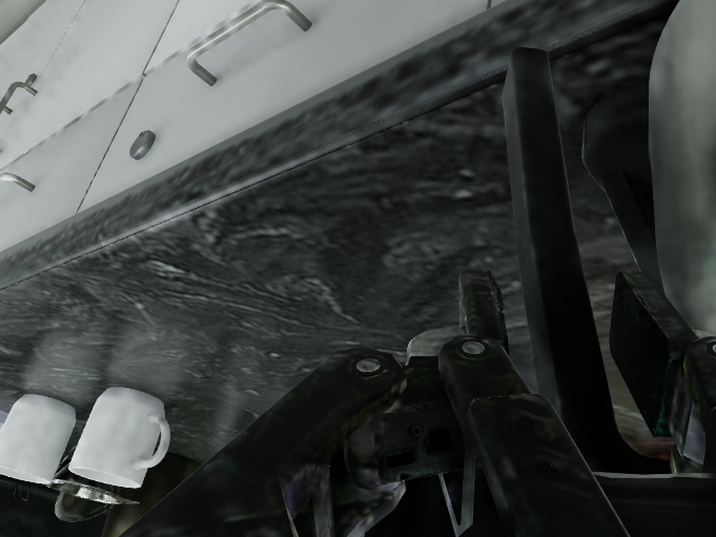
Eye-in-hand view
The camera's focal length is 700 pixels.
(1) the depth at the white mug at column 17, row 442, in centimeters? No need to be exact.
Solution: 87 centimeters
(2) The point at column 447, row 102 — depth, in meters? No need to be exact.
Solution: 0.30 meters
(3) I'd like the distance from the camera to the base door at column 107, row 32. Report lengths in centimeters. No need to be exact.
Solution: 85 centimeters
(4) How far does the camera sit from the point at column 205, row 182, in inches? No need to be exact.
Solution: 16 inches
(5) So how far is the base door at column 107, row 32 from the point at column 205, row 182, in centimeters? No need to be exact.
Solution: 54 centimeters
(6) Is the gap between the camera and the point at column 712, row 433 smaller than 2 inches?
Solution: No
